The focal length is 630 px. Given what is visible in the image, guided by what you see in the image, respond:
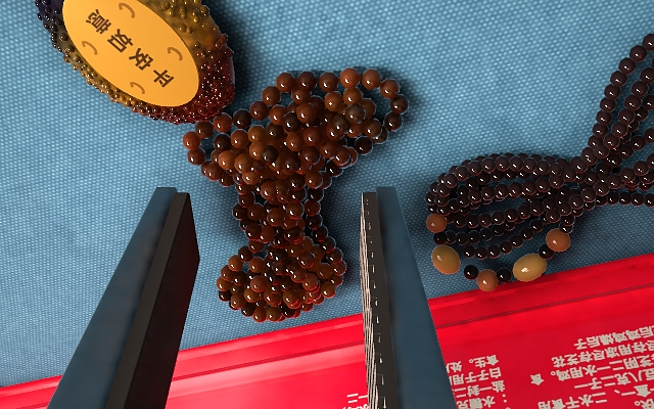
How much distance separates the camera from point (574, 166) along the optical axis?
138 mm

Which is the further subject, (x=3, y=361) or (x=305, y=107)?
(x=3, y=361)

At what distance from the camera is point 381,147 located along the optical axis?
0.461 feet

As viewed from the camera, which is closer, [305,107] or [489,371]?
[305,107]

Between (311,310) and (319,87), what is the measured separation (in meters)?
0.072

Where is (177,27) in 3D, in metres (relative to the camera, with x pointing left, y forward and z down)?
(0.027, 0.114, -0.032)

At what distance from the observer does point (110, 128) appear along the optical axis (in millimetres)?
137

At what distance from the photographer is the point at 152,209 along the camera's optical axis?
0.430 feet

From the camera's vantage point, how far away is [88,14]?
4.39 inches

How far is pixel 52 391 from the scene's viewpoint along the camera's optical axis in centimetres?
19.6

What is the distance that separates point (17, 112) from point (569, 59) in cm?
11.5

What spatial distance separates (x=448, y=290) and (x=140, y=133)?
0.090 m

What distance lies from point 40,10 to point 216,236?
67mm

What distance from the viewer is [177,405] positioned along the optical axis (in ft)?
0.578

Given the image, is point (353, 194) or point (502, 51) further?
point (353, 194)

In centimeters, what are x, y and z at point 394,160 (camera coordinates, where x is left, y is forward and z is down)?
(-1.5, 14.3, -1.0)

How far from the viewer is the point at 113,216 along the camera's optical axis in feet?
0.506

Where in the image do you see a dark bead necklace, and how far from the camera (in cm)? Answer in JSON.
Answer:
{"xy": [570, 202], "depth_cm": 14.2}
